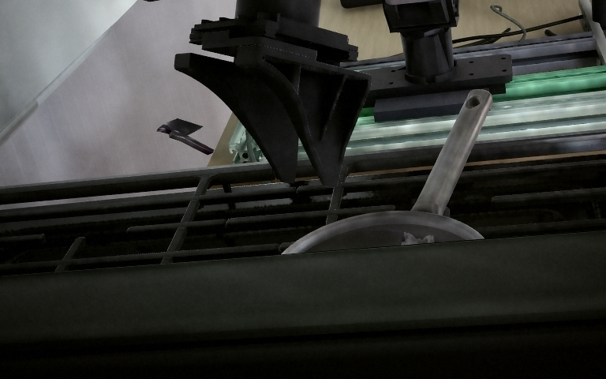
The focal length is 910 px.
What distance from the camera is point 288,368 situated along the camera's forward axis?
300 mm

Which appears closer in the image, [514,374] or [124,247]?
[514,374]

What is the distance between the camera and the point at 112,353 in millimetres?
313

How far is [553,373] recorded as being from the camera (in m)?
0.285

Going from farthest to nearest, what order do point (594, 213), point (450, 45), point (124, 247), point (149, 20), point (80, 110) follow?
1. point (149, 20)
2. point (80, 110)
3. point (450, 45)
4. point (124, 247)
5. point (594, 213)

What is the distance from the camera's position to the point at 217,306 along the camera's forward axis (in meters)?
0.315

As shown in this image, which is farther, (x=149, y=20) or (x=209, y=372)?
(x=149, y=20)

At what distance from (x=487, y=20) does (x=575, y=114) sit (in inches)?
17.61

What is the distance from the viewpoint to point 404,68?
1.178 m

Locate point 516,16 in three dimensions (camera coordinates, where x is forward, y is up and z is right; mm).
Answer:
(1465, 277, 343)

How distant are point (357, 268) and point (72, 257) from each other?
23.58 inches

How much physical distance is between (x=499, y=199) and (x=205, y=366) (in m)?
0.552

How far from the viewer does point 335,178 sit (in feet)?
2.058

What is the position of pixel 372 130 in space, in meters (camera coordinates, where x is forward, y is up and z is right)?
(1.114, 0.072, 0.085)

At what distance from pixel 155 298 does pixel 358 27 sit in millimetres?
1287

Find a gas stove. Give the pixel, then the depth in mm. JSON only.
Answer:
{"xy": [156, 180], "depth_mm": 976}

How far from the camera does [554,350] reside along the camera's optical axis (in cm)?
28.1

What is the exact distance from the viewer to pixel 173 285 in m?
0.330
